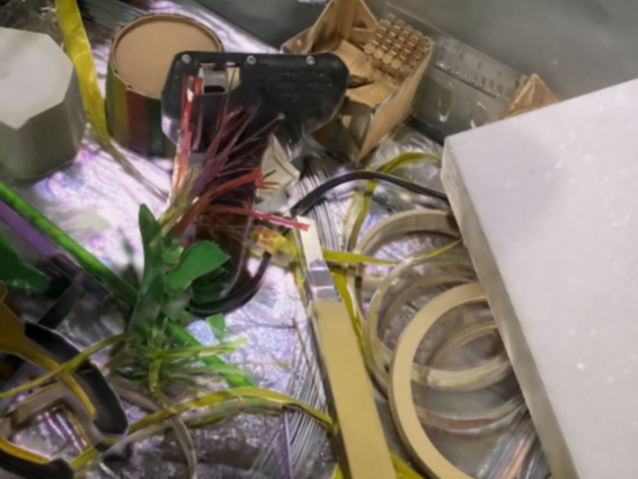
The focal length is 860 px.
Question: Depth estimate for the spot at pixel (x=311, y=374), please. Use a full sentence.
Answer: Seen from the camera, the spot at pixel (x=311, y=374) lies at a depth of 14.8 in.

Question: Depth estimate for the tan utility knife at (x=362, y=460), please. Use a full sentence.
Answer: Seen from the camera, the tan utility knife at (x=362, y=460) lies at a depth of 13.8 in.

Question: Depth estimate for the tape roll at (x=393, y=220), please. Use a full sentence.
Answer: Seen from the camera, the tape roll at (x=393, y=220) lies at a depth of 16.3 in.

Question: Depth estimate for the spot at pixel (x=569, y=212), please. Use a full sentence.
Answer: Seen from the camera, the spot at pixel (x=569, y=212) lies at a depth of 13.3 in.

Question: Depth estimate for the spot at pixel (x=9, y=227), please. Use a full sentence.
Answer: Seen from the camera, the spot at pixel (x=9, y=227) lies at a depth of 15.5 in.

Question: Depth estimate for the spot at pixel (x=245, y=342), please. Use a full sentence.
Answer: Seen from the camera, the spot at pixel (x=245, y=342) lies at a depth of 15.1 in.

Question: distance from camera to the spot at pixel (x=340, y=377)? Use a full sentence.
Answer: Seen from the camera, the spot at pixel (x=340, y=377) lies at a depth of 14.4 in.

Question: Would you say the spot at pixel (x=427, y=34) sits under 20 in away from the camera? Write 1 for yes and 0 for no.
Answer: 1

